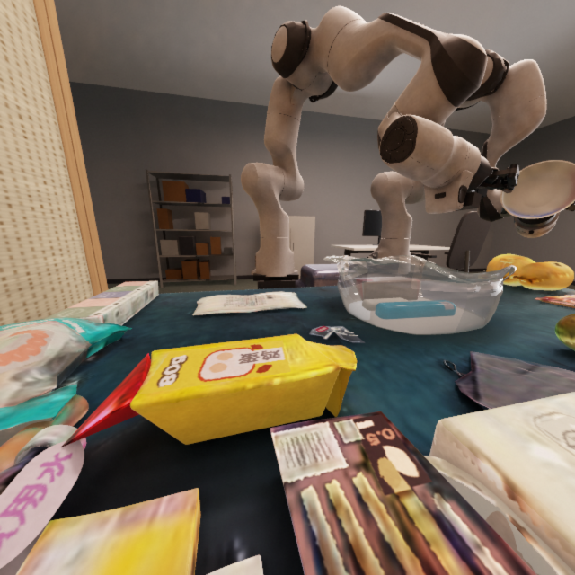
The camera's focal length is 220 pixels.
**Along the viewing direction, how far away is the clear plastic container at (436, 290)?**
Roughly 356mm from the viewpoint.

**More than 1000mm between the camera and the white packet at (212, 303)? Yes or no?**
No

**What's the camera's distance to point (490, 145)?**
691mm or so.

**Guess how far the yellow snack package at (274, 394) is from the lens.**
Roughly 166mm from the viewpoint.

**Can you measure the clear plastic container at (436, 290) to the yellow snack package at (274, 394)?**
They're about 321mm apart.

